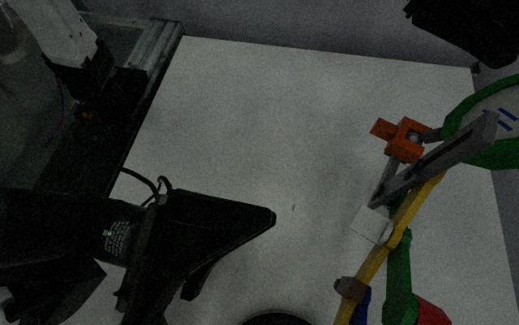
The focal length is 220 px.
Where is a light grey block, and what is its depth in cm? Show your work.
Position in the image: (368, 223)
Edge pixels: (365, 238), (379, 213)
Span in pixels = sqrt((379 - 365)^2 + (238 - 213)^2) = 29 px
Actual span ≈ 2.6 cm
Distance = focal length * actual span / span in pixels = 220 * 2.6 / 29 = 19.7 cm
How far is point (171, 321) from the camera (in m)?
0.35
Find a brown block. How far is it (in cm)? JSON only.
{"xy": [354, 288], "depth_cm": 18.7}
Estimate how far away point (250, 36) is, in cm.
60.0
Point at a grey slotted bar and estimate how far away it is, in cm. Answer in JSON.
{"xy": [447, 153], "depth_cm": 17.0}
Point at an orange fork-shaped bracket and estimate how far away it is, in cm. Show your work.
Position in the image: (396, 140)
Edge pixels: (391, 154), (407, 117)
Span in pixels = sqrt((407 - 391)^2 + (154 - 117)^2) = 40 px
Actual span ≈ 5.3 cm
Distance = focal length * actual span / span in pixels = 220 * 5.3 / 40 = 29.1 cm
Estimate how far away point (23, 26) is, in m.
0.61
